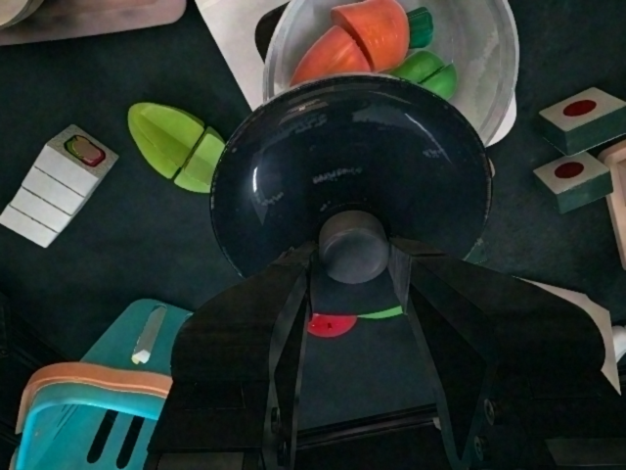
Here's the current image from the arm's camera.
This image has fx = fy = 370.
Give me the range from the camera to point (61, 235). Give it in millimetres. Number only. 335
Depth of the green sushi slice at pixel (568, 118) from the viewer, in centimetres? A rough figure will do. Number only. 25
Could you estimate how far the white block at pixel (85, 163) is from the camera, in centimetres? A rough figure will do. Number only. 26
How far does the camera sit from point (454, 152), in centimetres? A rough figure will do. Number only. 13
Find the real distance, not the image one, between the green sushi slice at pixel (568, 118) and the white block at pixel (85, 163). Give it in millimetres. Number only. 329
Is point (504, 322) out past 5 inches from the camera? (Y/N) N
